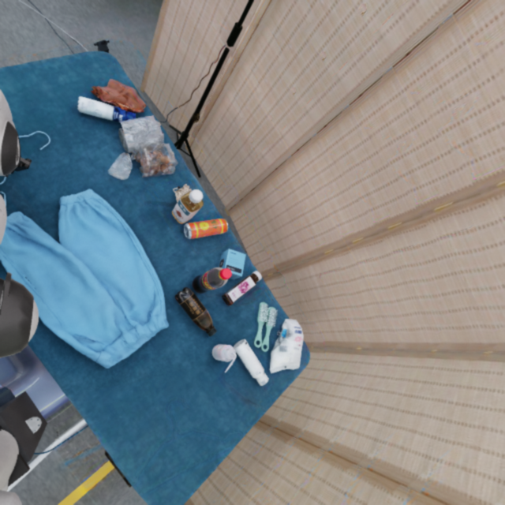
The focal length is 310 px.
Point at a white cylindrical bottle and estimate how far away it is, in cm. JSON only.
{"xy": [242, 346], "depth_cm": 104.7}
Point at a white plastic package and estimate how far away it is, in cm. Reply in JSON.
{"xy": [293, 346], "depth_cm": 111.4}
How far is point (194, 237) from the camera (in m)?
1.078
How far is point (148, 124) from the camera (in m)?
1.042
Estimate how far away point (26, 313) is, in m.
0.437
